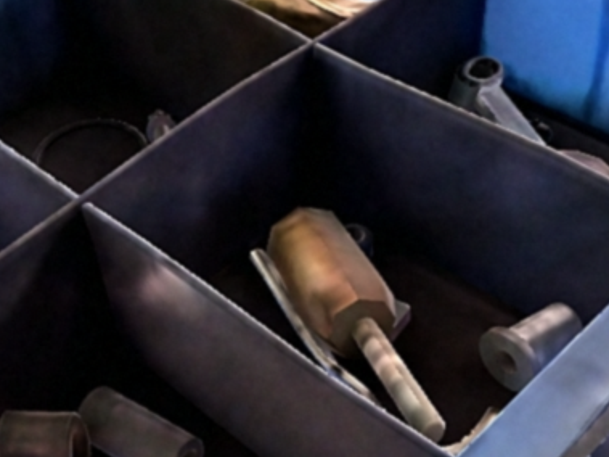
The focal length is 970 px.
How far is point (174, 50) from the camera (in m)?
0.400
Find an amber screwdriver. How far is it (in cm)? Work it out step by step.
Pixel: (325, 271)
Opposite edges: (332, 350), (394, 304)
Span in the image = sqrt((394 - 332)^2 + (350 - 304)^2) = 77 px
Physical span ≈ 2.5 cm
Distance = focal length * physical span / span in the image = 970 * 2.5 / 77 = 31.5 cm
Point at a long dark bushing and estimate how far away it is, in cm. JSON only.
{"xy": [156, 441], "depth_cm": 29.2}
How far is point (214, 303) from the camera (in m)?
0.261
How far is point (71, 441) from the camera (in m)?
0.289
